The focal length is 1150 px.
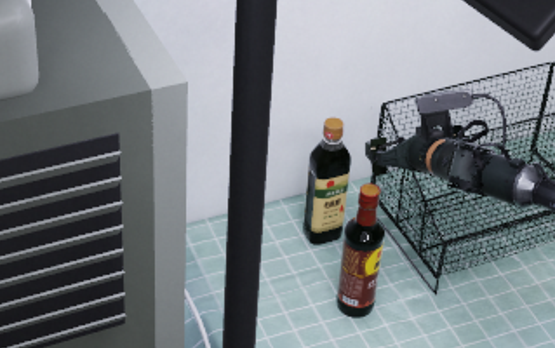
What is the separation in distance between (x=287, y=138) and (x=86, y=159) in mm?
781

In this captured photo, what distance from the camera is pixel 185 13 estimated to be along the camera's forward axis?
173.0cm

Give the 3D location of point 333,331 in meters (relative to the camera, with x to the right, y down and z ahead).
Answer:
(0.088, 0.247, 1.836)

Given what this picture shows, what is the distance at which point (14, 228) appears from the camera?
1254mm

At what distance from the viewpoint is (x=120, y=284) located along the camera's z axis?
4.605ft

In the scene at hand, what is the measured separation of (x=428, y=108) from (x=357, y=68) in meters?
0.345

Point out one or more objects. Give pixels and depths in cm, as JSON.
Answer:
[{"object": "dark seasoning bottle", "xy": [331, 160], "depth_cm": 186.9}, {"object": "dark soy sauce bottle", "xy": [348, 296], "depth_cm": 183.1}]

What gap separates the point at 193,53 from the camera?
1.784m

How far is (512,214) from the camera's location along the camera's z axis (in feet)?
6.599

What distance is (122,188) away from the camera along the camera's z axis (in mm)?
1312

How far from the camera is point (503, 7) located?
34.88 inches

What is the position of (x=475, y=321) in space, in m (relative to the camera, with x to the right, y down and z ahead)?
(0.319, 0.235, 1.870)

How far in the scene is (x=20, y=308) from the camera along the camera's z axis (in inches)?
53.40
